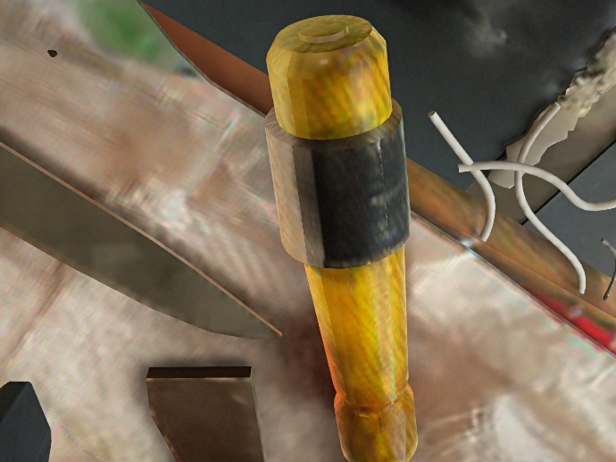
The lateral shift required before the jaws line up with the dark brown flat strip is 3 cm to the left.
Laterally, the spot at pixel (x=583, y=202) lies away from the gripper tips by 5 cm to the right.
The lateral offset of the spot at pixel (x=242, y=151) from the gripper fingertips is 2 cm to the left.
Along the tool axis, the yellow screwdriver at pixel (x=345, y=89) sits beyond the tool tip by 4 cm.
